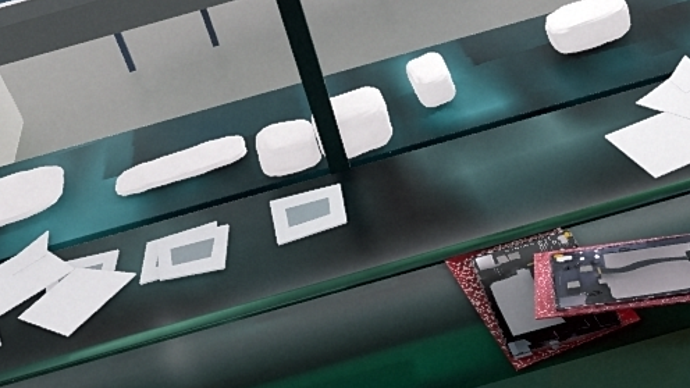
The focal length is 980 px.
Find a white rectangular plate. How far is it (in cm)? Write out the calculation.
Position in the image: (189, 256)
Opposite edges: (158, 259), (226, 246)
Span in pixels = √((226 - 158)² + (259 - 246)²) = 69 px
True span ≈ 12.8 cm
Depth = focal length × true span / span in pixels = 980 × 12.8 / 69 = 181.8 cm
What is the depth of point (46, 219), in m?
2.012
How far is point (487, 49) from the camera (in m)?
2.182
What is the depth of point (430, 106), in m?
2.010
